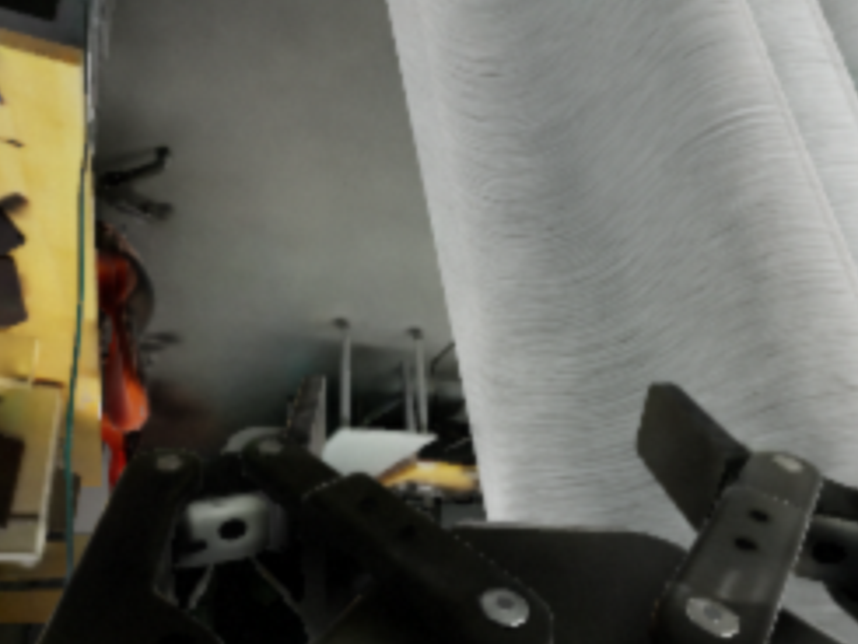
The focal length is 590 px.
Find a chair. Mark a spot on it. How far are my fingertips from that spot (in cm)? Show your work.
Where the fingertips would meet: pixel (476, 390), depth ≈ 17.3 cm
Chair: pixel (124, 358), depth ≈ 189.1 cm
Forward = object depth − fingertip depth = 189.1 − 17.3 = 171.8 cm
Right of the fingertips ≈ -77.6 cm
Down from the fingertips ≈ -4.5 cm
Straight-line distance = √(forward² + right² + down²) = √(171.8² + (-77.6)² + (-4.5)²) = 188.6 cm
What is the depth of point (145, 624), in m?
0.076
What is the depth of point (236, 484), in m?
0.114
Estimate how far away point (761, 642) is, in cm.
7.1
